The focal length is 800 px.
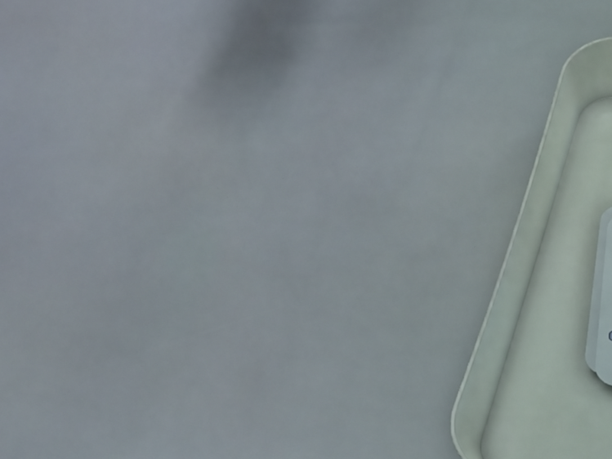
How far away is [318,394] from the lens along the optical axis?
1.479 feet

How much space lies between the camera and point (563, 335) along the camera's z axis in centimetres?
42.3

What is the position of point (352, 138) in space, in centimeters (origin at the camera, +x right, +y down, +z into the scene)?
(3.1, -6.1, 54.3)

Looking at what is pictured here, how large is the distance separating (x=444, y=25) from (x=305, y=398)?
284 millimetres

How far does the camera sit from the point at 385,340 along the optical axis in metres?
0.456

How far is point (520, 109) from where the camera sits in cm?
51.5

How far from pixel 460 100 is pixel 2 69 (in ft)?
1.329

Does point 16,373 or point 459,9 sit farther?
point 459,9

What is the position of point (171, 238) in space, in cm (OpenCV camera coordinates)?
(-9.1, 0.6, 54.4)

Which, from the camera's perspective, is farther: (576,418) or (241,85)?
(241,85)

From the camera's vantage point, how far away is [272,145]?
1.842ft

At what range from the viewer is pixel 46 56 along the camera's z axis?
27.27 inches

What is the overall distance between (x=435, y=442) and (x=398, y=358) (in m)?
0.053

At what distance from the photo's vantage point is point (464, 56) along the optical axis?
55.2cm

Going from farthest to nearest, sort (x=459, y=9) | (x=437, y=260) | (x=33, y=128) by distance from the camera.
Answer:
1. (x=33, y=128)
2. (x=459, y=9)
3. (x=437, y=260)

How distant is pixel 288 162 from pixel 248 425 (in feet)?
0.610

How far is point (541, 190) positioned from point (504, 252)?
4.1 cm

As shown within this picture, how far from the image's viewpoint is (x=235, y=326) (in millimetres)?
491

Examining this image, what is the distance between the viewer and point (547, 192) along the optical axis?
45.8 cm

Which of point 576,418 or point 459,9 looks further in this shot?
point 459,9

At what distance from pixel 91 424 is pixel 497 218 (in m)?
0.276

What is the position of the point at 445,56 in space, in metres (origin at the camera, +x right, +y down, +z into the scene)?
(0.095, -0.117, 0.557)

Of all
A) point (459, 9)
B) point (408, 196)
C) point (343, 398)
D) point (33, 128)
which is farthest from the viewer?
point (33, 128)
